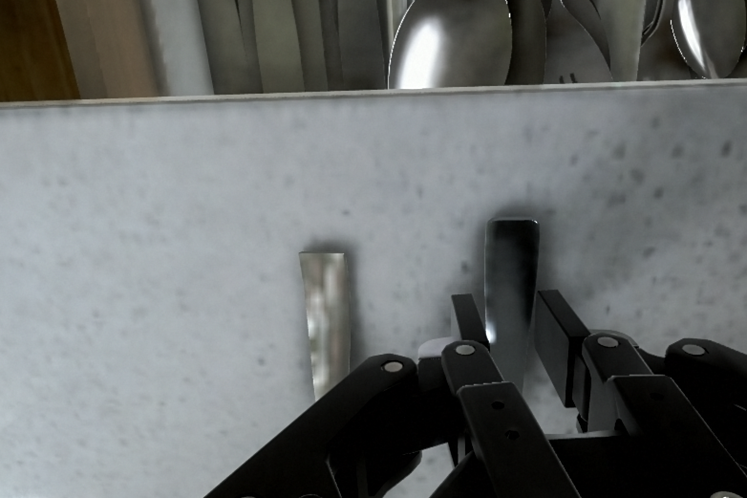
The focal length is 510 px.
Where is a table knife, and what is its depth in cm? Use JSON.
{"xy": [222, 54], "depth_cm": 29.4}
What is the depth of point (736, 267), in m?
0.174
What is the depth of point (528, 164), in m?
0.163
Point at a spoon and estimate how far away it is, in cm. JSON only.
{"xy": [713, 35], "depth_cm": 27.6}
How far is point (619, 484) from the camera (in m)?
0.085
